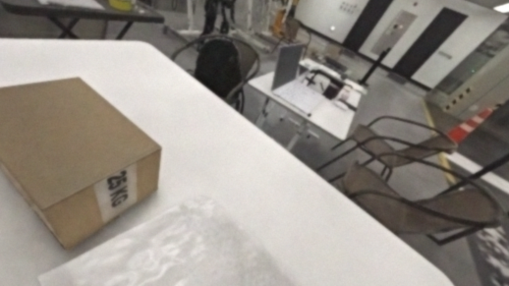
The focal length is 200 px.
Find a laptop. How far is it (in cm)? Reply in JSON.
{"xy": [287, 86], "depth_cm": 121.2}
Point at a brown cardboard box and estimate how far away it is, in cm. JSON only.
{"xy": [98, 179], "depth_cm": 22.8}
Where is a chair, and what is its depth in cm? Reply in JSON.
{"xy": [448, 211], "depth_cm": 103.6}
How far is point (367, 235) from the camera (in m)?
0.452
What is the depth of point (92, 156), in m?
0.246
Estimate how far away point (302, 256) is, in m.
0.363
